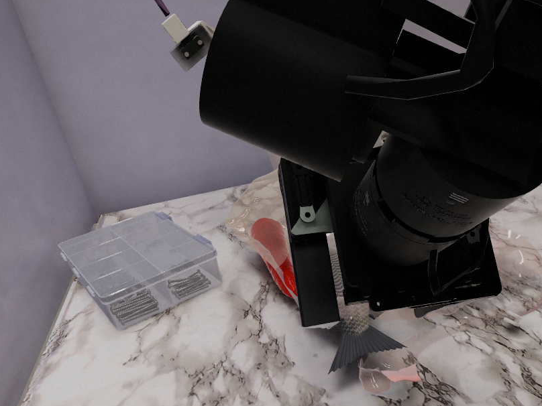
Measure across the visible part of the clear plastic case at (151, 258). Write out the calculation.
Real size: about 13.8 cm
Endpoints: (85, 289), (201, 235)
Size in the image = sqrt((201 - 85)^2 + (289 - 235)^2) = 128 px
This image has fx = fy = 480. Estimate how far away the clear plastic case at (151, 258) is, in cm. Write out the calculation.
Distance = focal length * real size / size in the image = 480 * 13.8 / 128 = 51.8 cm
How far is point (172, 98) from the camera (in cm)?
82.2
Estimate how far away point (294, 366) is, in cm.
41.9
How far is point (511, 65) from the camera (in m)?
0.141
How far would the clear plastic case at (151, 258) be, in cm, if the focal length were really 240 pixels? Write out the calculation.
Distance = focal length * real size / size in the image = 240 * 13.8 / 128 = 25.9 cm
